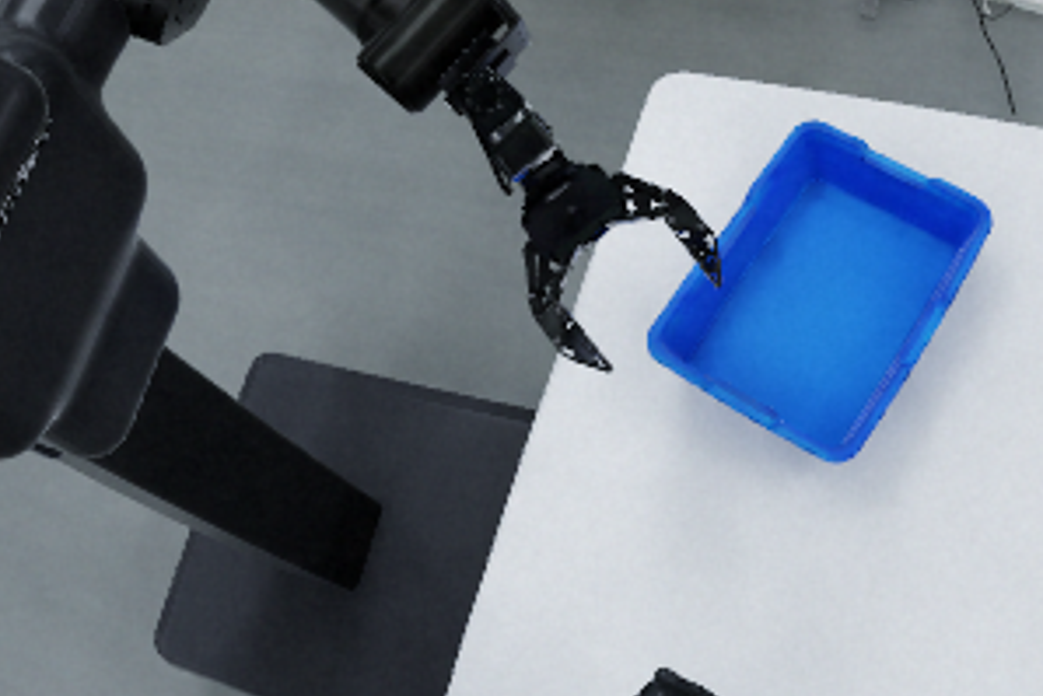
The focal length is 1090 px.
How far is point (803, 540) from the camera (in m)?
1.015
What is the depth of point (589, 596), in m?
1.031
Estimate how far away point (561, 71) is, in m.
2.298
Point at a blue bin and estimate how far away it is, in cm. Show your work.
Pixel: (852, 334)
Opposite edges: (724, 225), (926, 346)
Size in pixels = sqrt((926 - 724)^2 + (346 - 225)^2) = 235 px
Actual size: about 24.1 cm
Distance = focal length * actual size / size in pixels = 1090 * 24.1 / 235 = 111.8 cm
